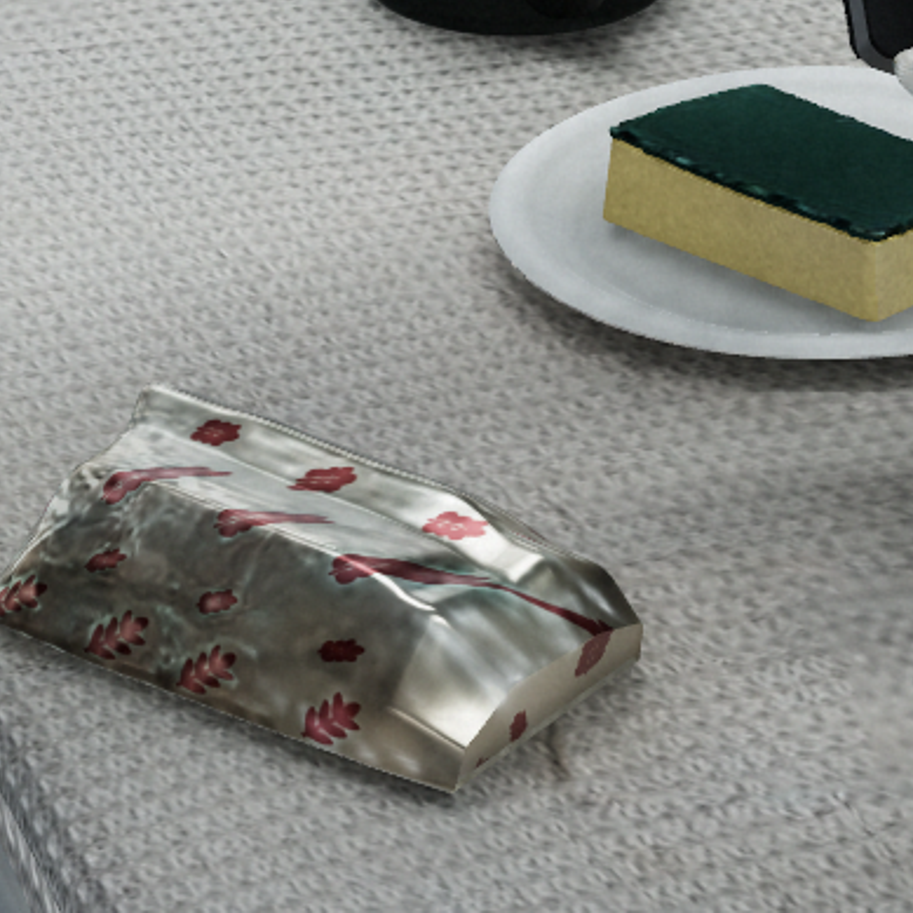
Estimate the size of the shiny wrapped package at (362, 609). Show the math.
Physical size: about 13.8 cm
Endpoints: (55, 493), (588, 694)
Size in the image = sqrt((588 - 55)^2 + (694 - 493)^2) = 570 px
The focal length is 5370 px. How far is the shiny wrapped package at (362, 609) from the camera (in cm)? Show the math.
Depth = focal length * physical size / size in the image = 5370 * 13.8 / 570 = 130.0 cm
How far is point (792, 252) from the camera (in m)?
1.425
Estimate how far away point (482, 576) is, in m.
1.231
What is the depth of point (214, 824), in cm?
119.3
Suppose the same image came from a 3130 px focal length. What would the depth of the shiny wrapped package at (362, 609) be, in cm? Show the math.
Depth = focal length * physical size / size in the image = 3130 * 13.8 / 570 = 75.8 cm
